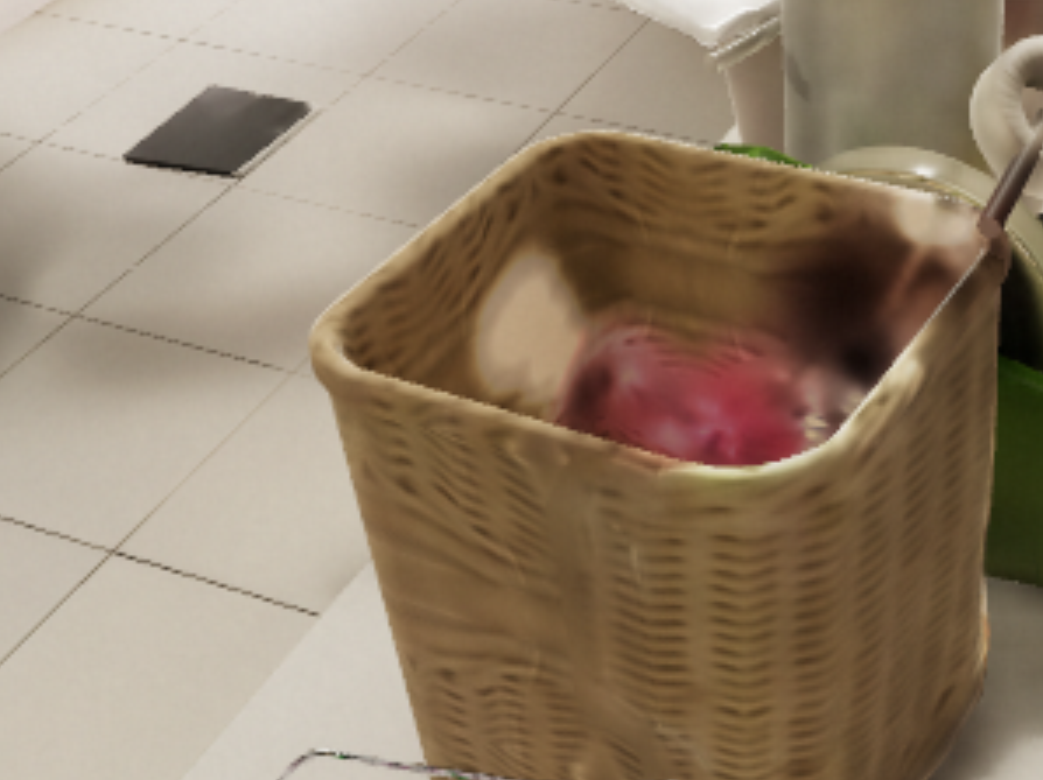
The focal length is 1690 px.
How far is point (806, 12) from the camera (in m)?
0.513
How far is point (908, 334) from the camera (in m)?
0.426
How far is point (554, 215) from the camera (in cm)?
43.7
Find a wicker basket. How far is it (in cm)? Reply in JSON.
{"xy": [579, 456], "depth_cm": 33.4}
